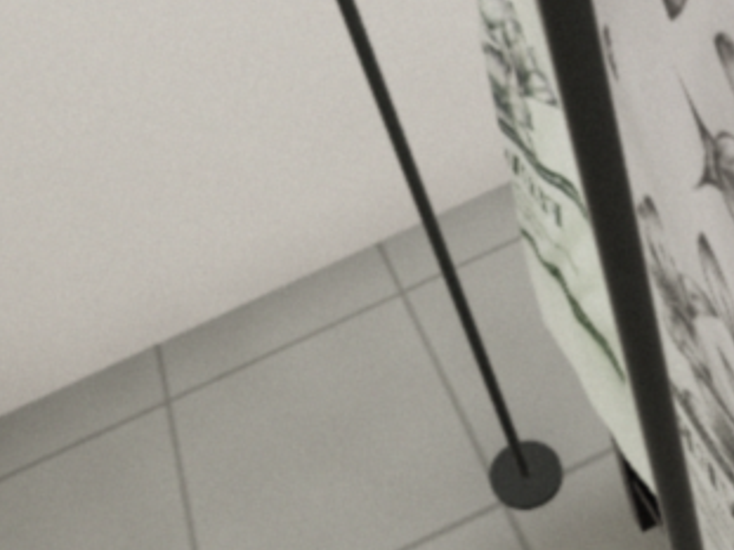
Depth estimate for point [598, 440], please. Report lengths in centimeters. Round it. 200 centimeters
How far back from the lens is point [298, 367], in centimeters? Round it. 236 centimeters
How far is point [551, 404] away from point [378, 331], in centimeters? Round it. 45 centimeters
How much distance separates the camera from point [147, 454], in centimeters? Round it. 233 centimeters
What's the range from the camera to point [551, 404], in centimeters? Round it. 208 centimeters
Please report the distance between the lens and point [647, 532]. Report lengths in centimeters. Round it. 185 centimeters
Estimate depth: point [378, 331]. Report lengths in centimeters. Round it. 236 centimeters
